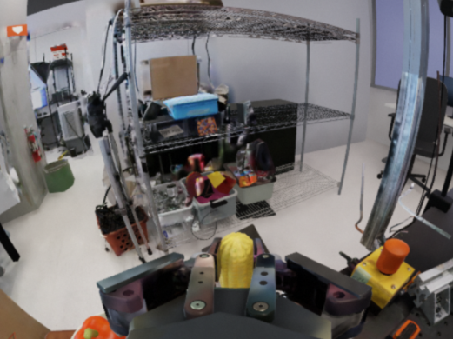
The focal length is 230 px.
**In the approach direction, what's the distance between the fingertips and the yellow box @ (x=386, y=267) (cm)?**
Around 5.7 cm

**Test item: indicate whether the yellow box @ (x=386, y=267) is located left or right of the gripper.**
Right

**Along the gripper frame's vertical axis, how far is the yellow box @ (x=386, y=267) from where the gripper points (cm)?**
6.7 cm down

